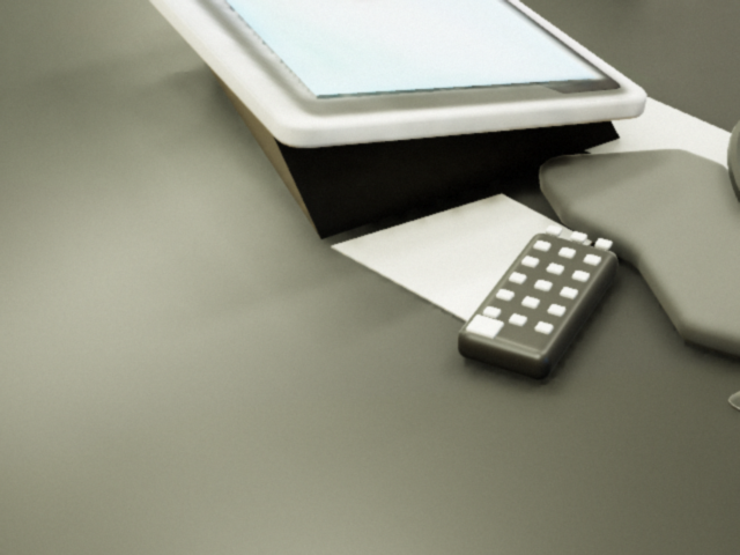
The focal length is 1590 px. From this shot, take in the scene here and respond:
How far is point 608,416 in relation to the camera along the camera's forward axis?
640 mm

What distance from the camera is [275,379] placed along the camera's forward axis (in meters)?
0.674

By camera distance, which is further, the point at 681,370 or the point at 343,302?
the point at 343,302

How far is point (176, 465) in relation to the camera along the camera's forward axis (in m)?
0.632

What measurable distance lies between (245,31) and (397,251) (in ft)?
0.435

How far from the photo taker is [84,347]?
27.60 inches

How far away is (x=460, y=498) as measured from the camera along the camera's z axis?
1.987ft

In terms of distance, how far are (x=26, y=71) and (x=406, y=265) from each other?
31.5cm

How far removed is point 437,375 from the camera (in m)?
0.669

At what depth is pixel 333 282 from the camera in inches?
28.77

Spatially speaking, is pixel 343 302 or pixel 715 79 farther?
pixel 715 79

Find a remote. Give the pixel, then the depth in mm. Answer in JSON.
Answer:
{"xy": [532, 345], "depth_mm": 657}

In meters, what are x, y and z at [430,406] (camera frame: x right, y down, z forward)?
(0.025, 0.053, 0.653)

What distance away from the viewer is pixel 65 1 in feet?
3.307

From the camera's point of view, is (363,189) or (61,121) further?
(61,121)

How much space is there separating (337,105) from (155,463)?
18.2 centimetres

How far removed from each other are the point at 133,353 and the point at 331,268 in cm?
10.3

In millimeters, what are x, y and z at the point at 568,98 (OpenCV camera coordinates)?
(93, -84, 748)
